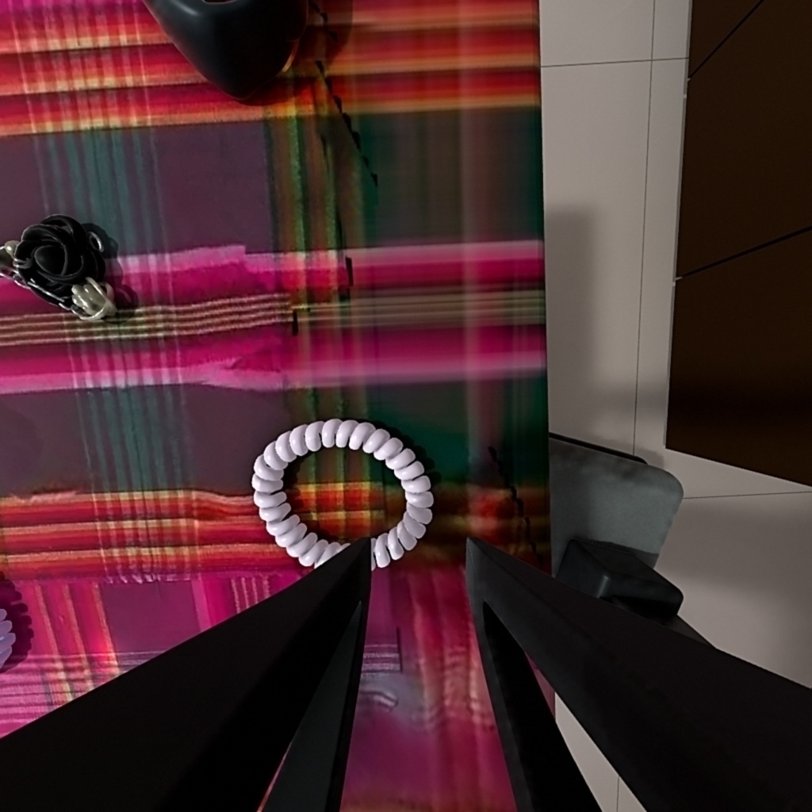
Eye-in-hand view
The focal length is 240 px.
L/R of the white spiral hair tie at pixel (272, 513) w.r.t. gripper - Left.
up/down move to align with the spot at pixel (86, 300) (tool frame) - 2.9 inches up.
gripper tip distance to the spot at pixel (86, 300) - 4.9 inches.
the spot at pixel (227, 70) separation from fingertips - 5.6 inches.
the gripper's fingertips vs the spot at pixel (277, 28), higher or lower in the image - Lower.
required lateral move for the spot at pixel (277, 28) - Left.
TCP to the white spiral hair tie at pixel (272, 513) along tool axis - 0.4 inches.
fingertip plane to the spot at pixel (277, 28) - 0.3 inches.
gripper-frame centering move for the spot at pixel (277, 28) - 1.5 inches left and 5.6 inches up.
